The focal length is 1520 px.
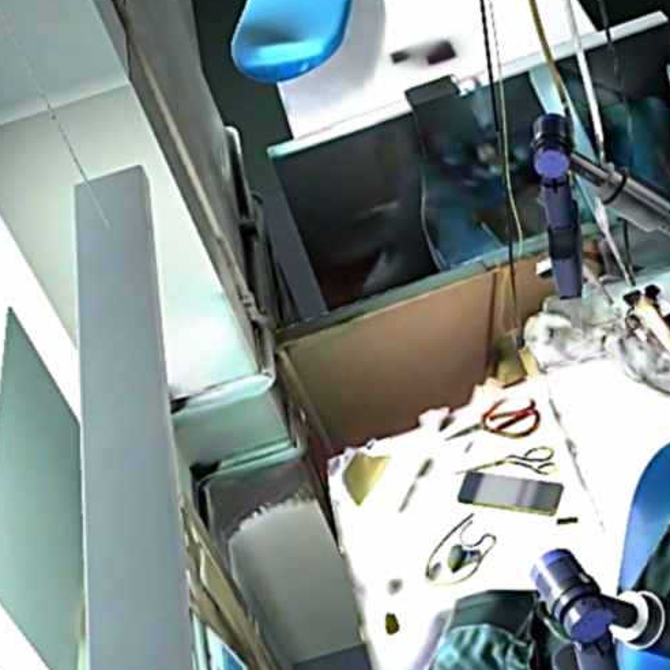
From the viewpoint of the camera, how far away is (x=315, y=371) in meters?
2.92

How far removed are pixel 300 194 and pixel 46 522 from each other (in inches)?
47.44

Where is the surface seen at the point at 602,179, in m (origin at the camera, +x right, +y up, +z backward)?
(0.438, 0.255, -2.478)

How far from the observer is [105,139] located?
2412mm

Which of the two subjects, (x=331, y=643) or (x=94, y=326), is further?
(x=331, y=643)

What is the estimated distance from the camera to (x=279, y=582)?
10.523 feet

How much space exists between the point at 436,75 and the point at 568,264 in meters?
1.17

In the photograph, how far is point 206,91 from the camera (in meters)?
3.24

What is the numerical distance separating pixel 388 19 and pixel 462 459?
4.770ft

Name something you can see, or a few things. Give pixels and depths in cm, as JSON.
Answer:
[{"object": "white hose", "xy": [579, 53], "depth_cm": 274.2}]

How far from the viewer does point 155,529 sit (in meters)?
1.58

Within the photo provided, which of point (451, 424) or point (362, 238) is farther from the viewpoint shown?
point (362, 238)

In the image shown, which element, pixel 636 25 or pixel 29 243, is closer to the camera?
pixel 29 243

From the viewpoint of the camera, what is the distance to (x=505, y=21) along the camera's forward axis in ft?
11.84

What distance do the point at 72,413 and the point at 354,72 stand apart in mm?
1323

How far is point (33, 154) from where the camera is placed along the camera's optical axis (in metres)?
2.41

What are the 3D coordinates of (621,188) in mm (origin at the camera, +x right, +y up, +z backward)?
(470, 240, -2478)

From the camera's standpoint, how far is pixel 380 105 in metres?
3.51
